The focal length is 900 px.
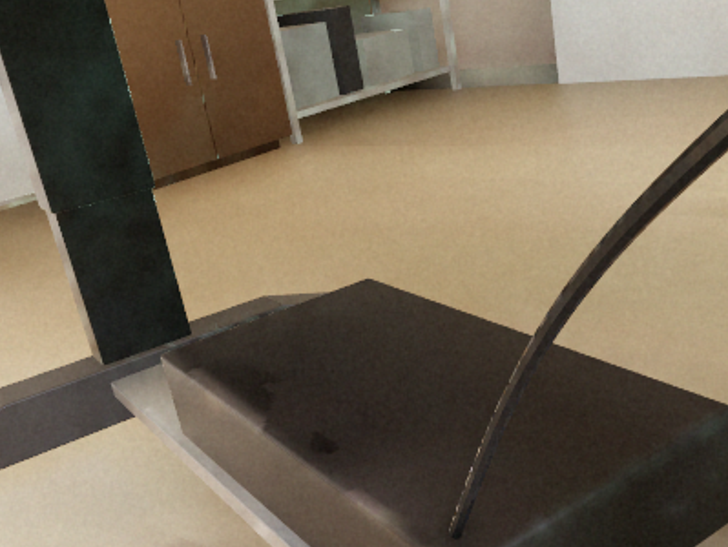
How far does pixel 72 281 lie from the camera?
1.07m

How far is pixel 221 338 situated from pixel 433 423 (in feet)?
1.02

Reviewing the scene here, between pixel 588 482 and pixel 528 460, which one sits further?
pixel 528 460

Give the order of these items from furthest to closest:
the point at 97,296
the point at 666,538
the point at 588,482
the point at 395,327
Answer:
1. the point at 97,296
2. the point at 395,327
3. the point at 666,538
4. the point at 588,482

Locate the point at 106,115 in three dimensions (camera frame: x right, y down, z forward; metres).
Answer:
(-0.280, -0.172, 1.028)

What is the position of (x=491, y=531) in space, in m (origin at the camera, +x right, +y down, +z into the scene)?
(0.073, 0.148, 0.507)

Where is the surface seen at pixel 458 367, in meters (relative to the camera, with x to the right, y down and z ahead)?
(0.077, 0.076, 0.723)

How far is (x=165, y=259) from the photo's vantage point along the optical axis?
1095 millimetres

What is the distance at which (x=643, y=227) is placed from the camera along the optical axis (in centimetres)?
26.1

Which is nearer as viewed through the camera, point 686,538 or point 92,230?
point 686,538

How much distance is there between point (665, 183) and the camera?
0.24 metres

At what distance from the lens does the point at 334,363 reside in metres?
0.78

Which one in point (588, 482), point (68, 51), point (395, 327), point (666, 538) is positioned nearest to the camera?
point (588, 482)

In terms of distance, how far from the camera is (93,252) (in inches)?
41.40

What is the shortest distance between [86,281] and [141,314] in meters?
0.07

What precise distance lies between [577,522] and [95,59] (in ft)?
2.44

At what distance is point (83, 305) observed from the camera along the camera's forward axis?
1.07m

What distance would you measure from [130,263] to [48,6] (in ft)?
0.94

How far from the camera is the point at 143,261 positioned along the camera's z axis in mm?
1082

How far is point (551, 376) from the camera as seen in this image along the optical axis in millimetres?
676

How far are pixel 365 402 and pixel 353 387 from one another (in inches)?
1.26

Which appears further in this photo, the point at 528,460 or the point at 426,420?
the point at 426,420

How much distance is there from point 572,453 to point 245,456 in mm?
292
